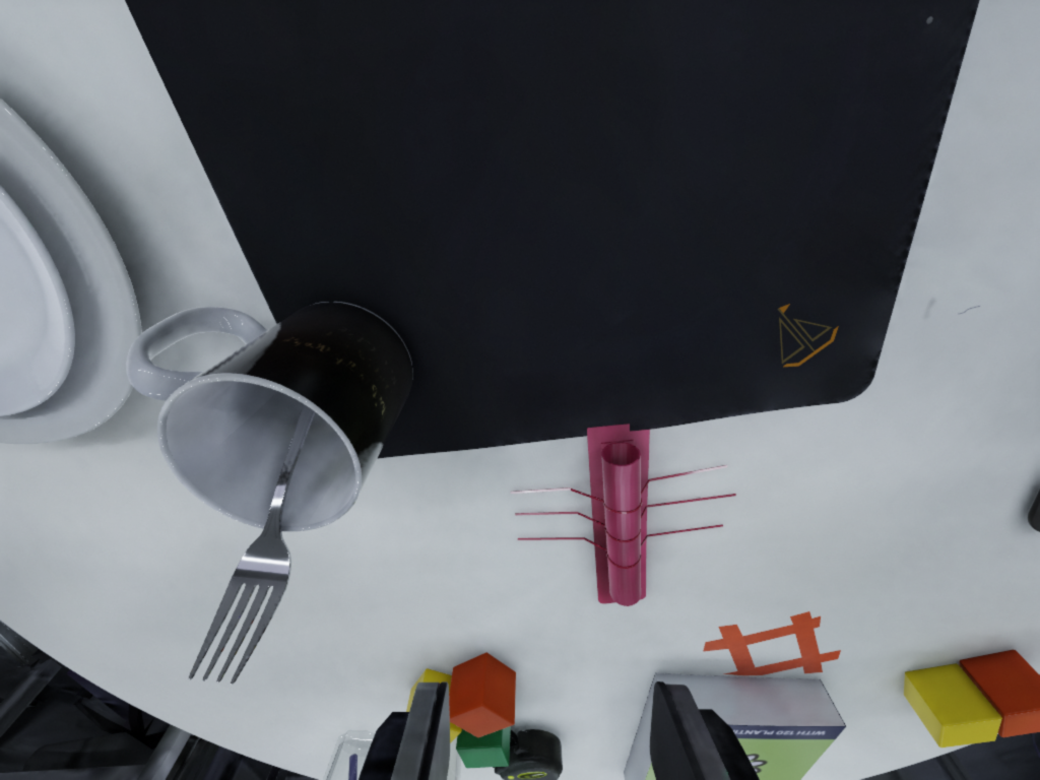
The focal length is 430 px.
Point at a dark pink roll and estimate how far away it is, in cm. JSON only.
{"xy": [612, 455], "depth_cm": 30.9}
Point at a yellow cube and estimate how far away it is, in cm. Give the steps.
Location: (959, 718)
Endpoints: (924, 724), (976, 687)
Apparent size = √((976 - 924)² + (724 - 687)²) = 64 px
Actual size ≈ 6.5 cm
Distance from the camera = focal length · actual size / apparent size = 430 · 6.5 / 64 = 43.7 cm
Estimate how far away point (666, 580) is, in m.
0.385
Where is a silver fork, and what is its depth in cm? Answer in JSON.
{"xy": [273, 560], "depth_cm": 20.6}
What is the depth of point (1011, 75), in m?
0.200
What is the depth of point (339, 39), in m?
0.197
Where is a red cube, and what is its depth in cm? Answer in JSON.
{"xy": [484, 710], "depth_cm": 40.8}
